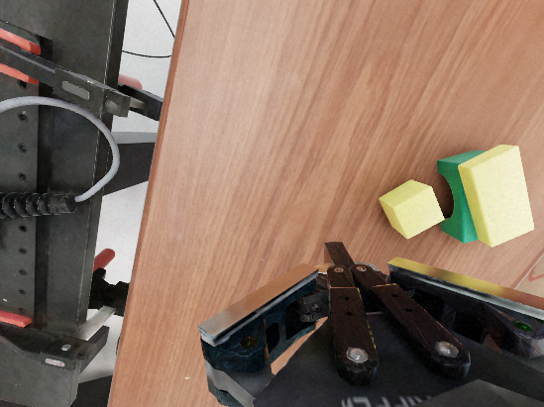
Is pixel (234, 274) to your left, gripper-wise? (yes/no)
Answer:
Yes
Ignoring left-right and up-down, how far ahead of the fingers along the tool axis is pixel (225, 48)?
Answer:
1.9 inches
Compute the distance along the gripper's forward axis from the finger tips to the yellow cube building block seen at (412, 208).
Answer:
0.7 inches
Does the end effector have to travel left to line up with the green arch block seen at (459, 222)? (yes/no)
Answer:
No
Before grasping the yellow cube building block seen at (412, 208), does the gripper need to go left? (yes/no)
Answer:
No
Work out how much the end effector should move sideways and vertically to point at pixel (225, 48).
Answer:
Left: 2.8 inches, up: 5.1 inches
How far is the green arch block seen at (459, 222) beyond where the jaws currently end, along the gripper axis?
Answer:
0.8 inches
